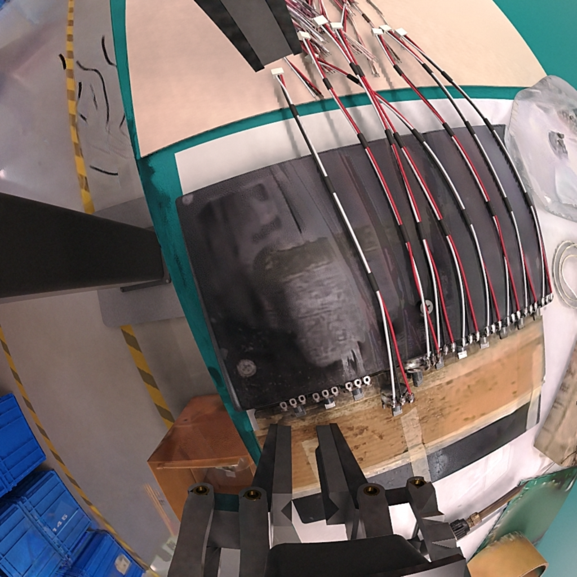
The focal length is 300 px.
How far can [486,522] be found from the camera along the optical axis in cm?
18.2

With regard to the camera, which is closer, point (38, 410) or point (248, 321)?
point (248, 321)

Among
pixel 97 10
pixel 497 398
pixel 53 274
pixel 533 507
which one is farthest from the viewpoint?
pixel 97 10

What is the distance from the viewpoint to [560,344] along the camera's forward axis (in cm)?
17.4

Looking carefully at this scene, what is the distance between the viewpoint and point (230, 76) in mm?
157

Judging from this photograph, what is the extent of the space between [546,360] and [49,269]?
2.142 feet

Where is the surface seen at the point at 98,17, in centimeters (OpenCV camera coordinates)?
(-98.5, -140.5, 84.4)

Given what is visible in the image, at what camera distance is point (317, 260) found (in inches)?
5.52

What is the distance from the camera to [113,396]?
3.184 ft

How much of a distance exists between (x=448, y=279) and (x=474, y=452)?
0.457 ft

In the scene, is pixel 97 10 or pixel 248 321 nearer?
pixel 248 321

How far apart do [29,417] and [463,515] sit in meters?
1.716

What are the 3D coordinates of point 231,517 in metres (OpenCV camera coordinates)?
(-0.020, 0.079, 0.080)

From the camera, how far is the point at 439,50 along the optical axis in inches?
6.11

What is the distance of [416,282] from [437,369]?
0.217 feet

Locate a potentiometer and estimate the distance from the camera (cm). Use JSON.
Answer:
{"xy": [298, 403], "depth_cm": 14.7}

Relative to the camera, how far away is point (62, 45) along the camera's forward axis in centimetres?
85.2

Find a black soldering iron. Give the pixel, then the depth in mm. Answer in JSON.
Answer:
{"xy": [460, 527], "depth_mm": 166}

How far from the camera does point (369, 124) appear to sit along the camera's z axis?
0.163 metres
